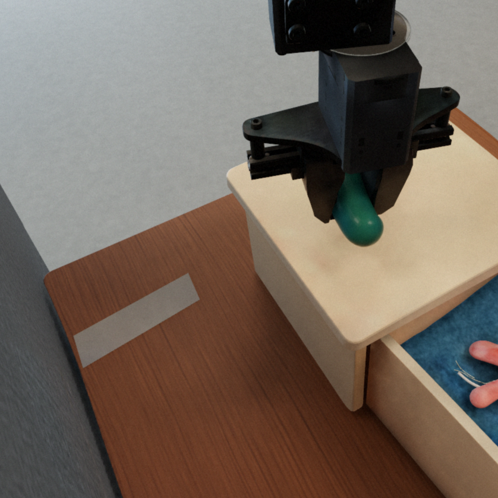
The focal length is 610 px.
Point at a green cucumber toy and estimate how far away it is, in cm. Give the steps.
Pixel: (346, 209)
Edges: (335, 220), (371, 203)
Span in the image = sqrt((371 - 335)**2 + (220 - 203)**2) = 40 px
Actual span ~ 2.0 cm
Distance = focal length * actual span / span in the image = 610 * 2.0 / 40 = 30.5 cm
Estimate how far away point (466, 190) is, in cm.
36.5
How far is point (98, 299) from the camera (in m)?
0.449
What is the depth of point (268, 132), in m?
0.266
